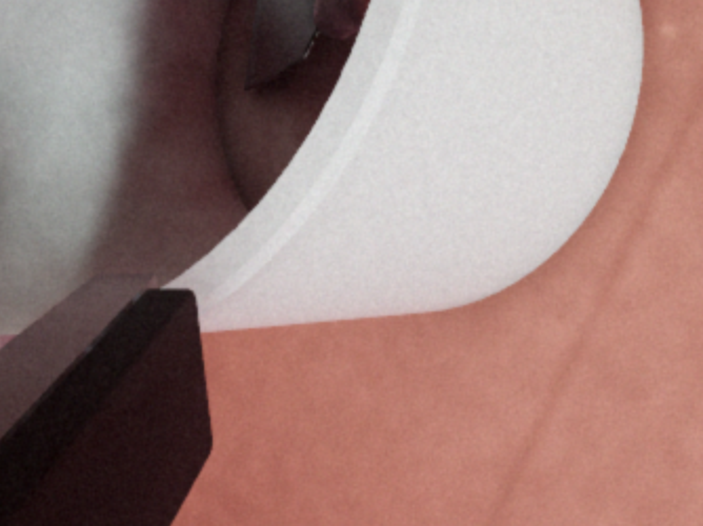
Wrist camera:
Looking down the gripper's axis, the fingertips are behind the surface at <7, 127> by 11.4 inches.
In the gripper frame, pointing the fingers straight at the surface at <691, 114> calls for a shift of 2.2 inches right and 1.6 inches down.
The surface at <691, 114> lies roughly 12.8 inches from the fingertips.
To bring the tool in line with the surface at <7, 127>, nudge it left.
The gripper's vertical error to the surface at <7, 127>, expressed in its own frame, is 1.5 inches down.
